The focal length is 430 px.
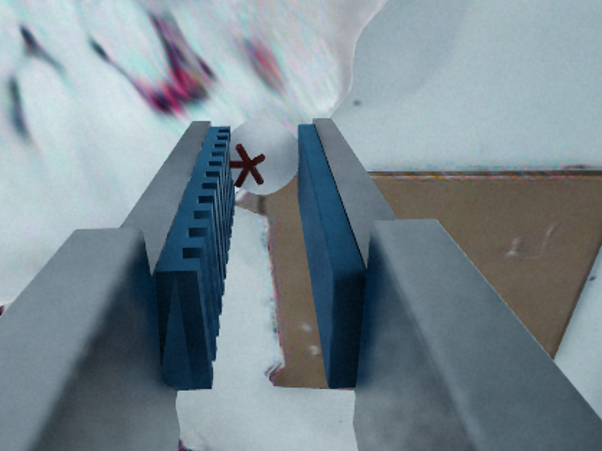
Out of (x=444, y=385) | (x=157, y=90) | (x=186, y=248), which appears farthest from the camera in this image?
(x=157, y=90)

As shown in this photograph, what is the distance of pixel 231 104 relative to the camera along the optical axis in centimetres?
10.9

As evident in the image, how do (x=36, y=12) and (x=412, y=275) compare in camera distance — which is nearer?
(x=412, y=275)

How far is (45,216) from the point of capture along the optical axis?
3.47 inches

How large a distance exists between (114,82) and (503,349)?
4.24 inches

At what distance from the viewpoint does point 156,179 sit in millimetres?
58

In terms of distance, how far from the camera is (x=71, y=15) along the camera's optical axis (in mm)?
108

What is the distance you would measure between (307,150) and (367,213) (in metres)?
0.023

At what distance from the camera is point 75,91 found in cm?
10.3

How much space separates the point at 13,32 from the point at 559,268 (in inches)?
8.66

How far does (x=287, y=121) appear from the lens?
113 mm

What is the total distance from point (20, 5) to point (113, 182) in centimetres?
5.4

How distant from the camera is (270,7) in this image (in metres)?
0.112

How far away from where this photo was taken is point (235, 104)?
0.109 metres

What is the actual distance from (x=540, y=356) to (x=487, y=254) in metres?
0.187

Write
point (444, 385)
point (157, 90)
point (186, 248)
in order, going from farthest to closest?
point (157, 90) > point (186, 248) > point (444, 385)

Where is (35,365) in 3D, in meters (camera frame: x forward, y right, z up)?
(0.023, -0.014, -0.008)

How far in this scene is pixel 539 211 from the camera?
0.597 feet

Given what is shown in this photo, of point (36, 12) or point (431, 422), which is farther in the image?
point (36, 12)

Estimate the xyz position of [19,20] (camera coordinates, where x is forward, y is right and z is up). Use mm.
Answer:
(105, -71, 52)

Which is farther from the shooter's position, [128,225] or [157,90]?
[157,90]

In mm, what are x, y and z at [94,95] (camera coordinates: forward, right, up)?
(103, -51, 32)
